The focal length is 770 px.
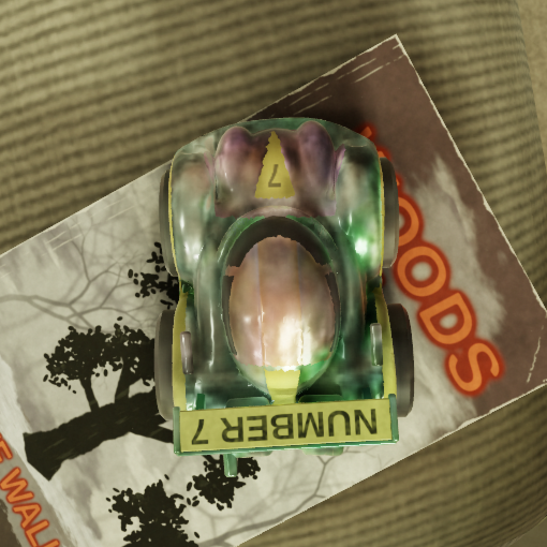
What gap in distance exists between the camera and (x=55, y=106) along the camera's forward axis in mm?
245

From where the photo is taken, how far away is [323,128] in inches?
7.50

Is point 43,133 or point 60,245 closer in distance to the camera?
point 60,245

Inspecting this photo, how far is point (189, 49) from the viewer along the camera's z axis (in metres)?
0.239

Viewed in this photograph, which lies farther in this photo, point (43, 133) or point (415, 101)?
point (43, 133)

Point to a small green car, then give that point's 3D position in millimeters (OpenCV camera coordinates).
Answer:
[301, 327], at (6, 12, 168)

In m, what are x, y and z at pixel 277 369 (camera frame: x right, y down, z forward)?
(0.001, 0.021, 0.171)

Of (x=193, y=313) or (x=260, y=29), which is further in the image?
(x=260, y=29)

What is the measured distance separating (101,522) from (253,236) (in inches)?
4.07

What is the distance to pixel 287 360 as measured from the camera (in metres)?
0.170

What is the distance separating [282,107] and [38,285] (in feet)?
0.283

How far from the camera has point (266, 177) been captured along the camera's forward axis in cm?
18.2

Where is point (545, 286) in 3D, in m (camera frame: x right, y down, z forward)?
(0.101, 0.005, 0.292)

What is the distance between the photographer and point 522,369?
218 mm

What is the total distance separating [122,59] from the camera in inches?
9.44

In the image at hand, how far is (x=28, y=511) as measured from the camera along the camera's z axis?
22.1 cm

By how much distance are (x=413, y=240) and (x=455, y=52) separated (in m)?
0.084

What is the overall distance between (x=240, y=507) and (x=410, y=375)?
0.067 metres
